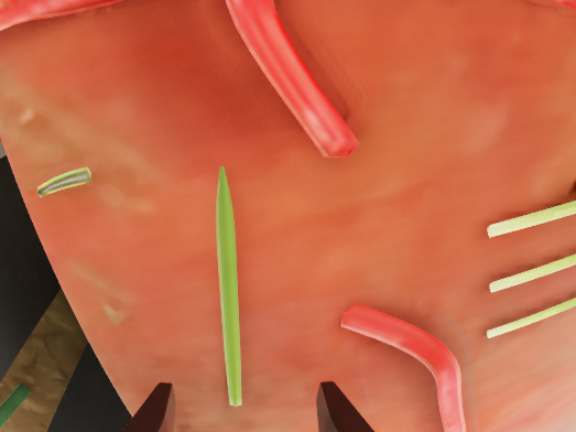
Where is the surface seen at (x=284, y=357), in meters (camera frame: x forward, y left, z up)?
(0.150, 0.000, -0.057)

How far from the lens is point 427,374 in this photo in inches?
6.46

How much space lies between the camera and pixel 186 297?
0.133 m

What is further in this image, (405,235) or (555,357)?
(555,357)

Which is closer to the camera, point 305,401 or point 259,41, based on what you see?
point 259,41

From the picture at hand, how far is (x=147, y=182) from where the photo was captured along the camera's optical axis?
0.113m

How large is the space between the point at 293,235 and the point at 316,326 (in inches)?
1.62

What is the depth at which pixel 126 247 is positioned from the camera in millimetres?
122

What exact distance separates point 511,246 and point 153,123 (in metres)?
0.136

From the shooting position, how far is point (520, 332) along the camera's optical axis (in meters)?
0.160

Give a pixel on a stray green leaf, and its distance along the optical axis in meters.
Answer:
[228, 330], 0.139 meters

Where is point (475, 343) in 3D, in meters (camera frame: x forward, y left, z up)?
(0.158, -0.087, -0.057)

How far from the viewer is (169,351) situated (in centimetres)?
14.4

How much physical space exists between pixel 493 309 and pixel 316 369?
81 mm

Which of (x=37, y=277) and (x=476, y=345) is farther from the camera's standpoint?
(x=37, y=277)

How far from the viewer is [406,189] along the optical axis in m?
0.122

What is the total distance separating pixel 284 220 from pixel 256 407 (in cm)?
9.6

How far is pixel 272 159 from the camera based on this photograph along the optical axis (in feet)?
0.373
